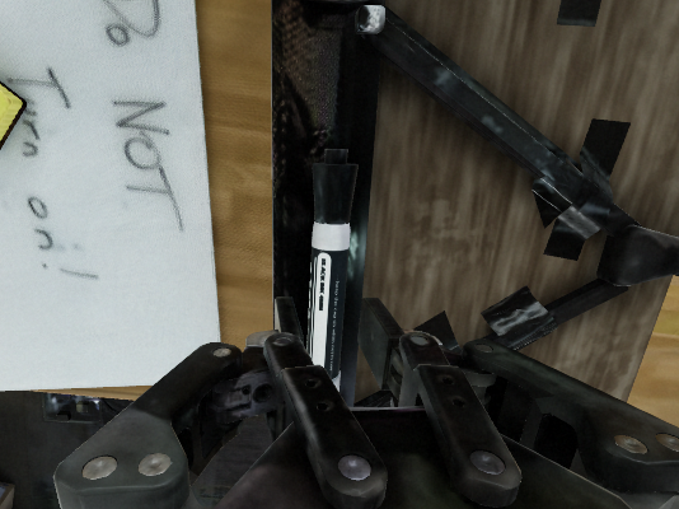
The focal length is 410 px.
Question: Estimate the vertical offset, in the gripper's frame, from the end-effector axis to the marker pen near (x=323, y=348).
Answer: 0.020 metres down

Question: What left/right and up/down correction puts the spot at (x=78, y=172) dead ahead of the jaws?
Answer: 0.178 metres left / 0.041 metres up

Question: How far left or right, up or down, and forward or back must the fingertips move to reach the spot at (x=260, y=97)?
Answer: 0.020 metres left / 0.100 metres up / 0.230 metres forward

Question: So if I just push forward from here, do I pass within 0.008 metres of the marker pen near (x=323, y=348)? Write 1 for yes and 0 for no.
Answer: 0

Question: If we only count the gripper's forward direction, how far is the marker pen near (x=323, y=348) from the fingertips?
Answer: 0.011 metres

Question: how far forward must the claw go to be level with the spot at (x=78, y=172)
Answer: 0.228 metres

